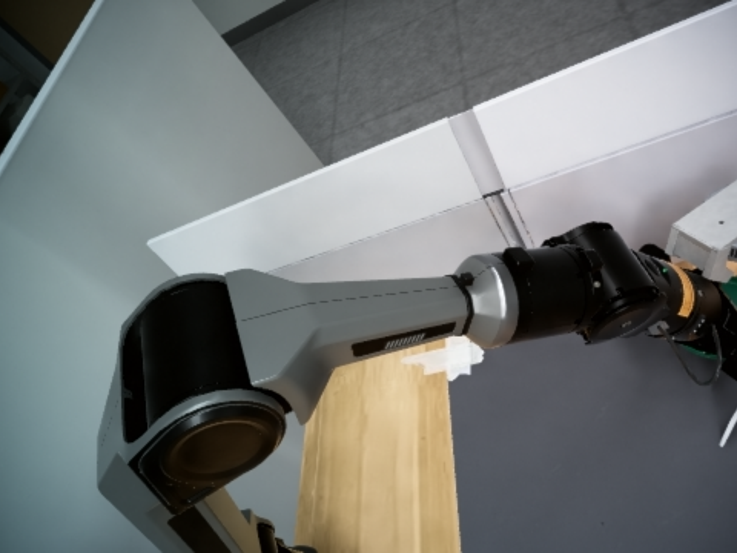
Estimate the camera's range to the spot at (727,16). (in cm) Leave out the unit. 36.8
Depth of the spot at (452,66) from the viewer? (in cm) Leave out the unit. 221.8
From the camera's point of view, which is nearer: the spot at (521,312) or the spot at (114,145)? spot at (521,312)
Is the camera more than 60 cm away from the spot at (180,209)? Yes
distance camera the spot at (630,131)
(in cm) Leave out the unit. 43.3
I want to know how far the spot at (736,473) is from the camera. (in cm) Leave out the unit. 44.9
